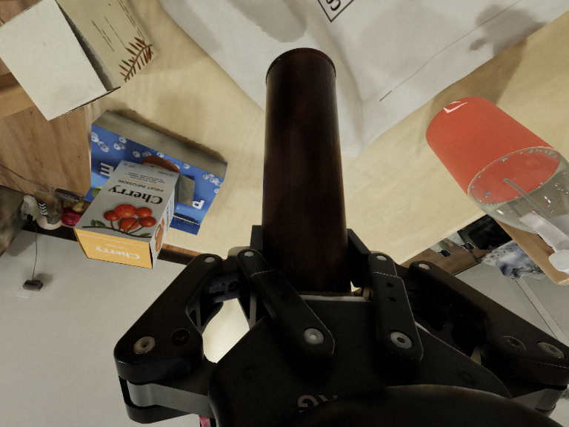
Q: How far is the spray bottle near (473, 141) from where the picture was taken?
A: 30.7 centimeters
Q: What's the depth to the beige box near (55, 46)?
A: 18.8 centimeters
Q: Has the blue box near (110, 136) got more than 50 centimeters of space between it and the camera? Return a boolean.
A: False
